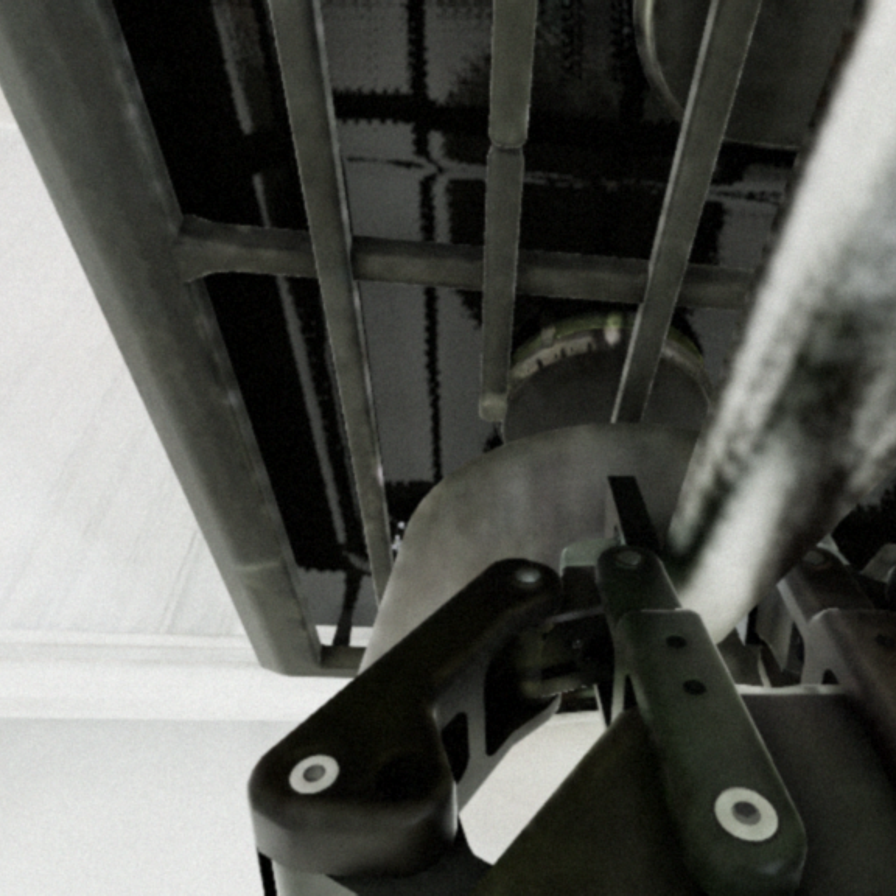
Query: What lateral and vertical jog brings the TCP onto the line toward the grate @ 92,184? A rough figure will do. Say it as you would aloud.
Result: Fifteen centimetres to the left and eight centimetres up.
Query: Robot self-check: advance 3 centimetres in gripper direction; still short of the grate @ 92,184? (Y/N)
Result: Y.
